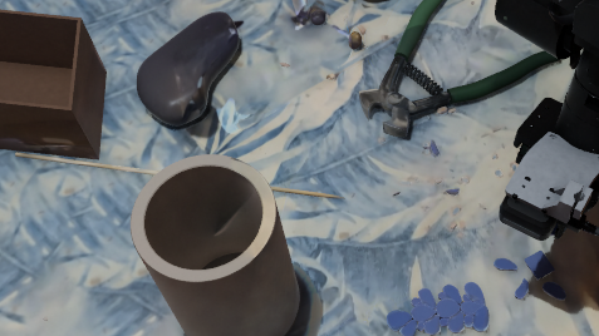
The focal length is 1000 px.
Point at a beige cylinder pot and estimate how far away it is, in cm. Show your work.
Pixel: (209, 204)
Opposite edges: (153, 278), (284, 234)
Apparent span = sqrt((284 - 153)**2 + (278 - 234)**2) = 138 px
Real span ~ 9.7 cm
Distance = focal length * real span / apparent span = 1000 * 9.7 / 138 = 70.3 cm
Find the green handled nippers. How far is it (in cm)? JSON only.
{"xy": [381, 95], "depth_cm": 91.8}
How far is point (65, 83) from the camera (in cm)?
93.1
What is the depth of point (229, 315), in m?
0.734
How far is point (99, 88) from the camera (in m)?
0.914
